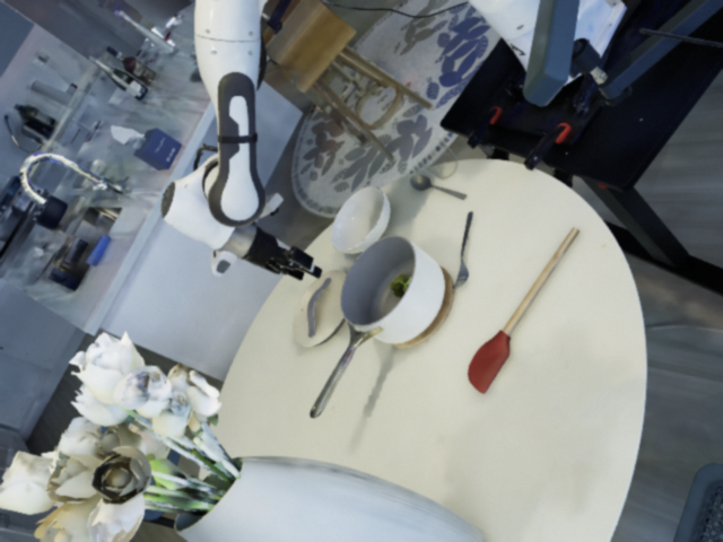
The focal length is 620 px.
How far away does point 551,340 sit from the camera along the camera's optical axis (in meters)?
1.005

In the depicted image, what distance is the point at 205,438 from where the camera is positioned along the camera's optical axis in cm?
62.5

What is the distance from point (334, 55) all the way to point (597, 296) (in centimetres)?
178.2

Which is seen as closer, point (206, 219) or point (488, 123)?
point (206, 219)

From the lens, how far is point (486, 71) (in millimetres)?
1515

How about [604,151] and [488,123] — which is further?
[488,123]

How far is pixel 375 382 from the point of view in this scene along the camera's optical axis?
1.255 metres

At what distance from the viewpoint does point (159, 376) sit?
0.581 m

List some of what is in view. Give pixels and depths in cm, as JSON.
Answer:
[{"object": "silver spoon", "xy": [423, 180], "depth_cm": 145.5}, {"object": "white bowl", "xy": [371, 220], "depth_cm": 152.7}, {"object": "white pot", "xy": [383, 264], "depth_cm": 131.3}, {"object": "red spatula", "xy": [494, 353], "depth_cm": 106.0}]

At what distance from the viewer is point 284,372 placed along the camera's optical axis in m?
1.502

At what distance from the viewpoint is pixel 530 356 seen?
3.347 feet

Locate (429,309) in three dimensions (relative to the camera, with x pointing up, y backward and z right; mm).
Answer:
(-73, -1167, 128)

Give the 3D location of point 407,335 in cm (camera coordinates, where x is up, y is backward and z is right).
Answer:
(-12.4, -118.4, 8.7)

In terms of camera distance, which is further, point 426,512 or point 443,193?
point 443,193

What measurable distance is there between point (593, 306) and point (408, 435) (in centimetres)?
39.9

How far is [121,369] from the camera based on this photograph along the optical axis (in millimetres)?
574

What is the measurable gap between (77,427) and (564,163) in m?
0.952

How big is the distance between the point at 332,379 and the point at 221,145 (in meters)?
0.463
